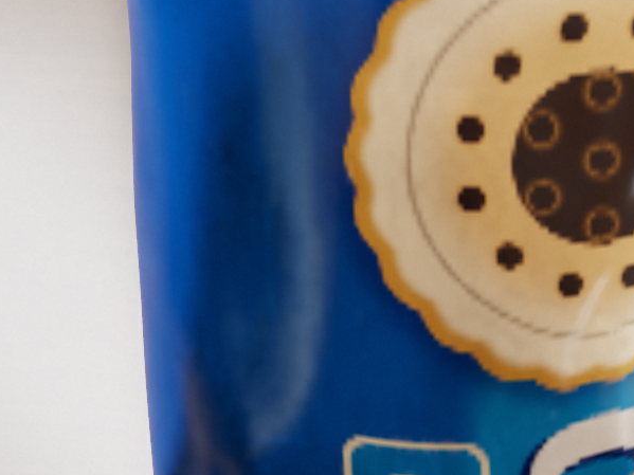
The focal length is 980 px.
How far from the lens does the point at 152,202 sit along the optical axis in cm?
6.9

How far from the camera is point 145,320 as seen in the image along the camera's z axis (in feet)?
0.25

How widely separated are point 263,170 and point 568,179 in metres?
0.02

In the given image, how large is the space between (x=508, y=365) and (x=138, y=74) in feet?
0.10

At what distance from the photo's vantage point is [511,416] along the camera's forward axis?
60 mm

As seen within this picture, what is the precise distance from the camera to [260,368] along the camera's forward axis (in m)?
0.06

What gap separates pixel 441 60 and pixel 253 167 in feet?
0.04

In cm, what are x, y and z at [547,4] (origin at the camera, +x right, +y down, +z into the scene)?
(1.3, -1.3, 5.2)

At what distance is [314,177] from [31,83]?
0.06 metres

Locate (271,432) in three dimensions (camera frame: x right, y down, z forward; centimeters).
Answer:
(-0.3, 1.2, 6.5)

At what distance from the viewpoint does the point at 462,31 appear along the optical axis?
52 mm

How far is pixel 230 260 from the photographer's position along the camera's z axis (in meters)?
0.06

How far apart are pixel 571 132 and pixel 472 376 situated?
0.052 feet

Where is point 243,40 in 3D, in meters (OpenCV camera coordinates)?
(-0.004, -0.011, 0.057)

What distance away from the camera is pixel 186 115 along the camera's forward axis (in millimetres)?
63

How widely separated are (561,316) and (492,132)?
1.2 centimetres

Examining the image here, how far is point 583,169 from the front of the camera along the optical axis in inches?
2.19

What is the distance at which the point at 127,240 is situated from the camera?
0.11 m
